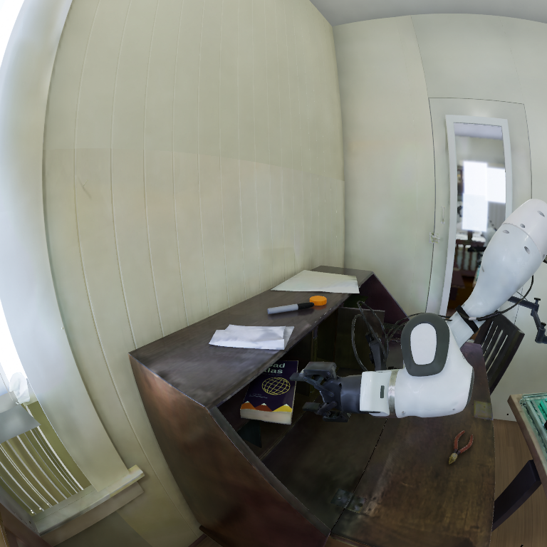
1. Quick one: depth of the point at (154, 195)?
around 56.3 centimeters
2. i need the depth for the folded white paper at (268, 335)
around 60.4 centimeters
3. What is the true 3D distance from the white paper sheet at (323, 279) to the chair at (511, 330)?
around 96.8 centimeters
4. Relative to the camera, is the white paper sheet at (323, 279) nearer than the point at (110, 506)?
no
